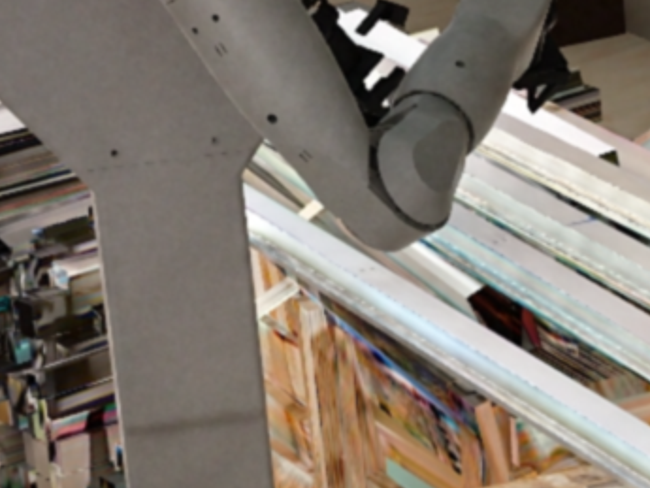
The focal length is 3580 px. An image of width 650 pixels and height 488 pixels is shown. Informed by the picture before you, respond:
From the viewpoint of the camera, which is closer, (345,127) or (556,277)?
(345,127)

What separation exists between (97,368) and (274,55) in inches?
81.30

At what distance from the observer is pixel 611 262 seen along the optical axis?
12.904 feet

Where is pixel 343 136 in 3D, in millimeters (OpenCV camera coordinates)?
(19, -106, 3528)

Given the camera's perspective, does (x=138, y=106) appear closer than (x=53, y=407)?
Yes

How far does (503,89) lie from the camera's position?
3740mm

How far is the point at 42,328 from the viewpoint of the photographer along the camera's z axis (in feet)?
18.18

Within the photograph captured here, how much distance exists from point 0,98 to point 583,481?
0.77 meters

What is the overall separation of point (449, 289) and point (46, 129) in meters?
0.95

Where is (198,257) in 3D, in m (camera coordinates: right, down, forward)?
(-0.133, 0.014, 3.784)

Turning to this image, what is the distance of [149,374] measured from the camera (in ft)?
12.52

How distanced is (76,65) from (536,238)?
2.073 feet

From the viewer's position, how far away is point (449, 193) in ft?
11.76

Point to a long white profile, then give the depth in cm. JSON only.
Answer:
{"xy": [483, 245], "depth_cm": 399.3}

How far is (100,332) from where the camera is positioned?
18.266ft

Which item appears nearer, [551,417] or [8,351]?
[551,417]

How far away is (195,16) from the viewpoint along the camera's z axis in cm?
350.4

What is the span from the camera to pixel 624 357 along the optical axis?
3679mm
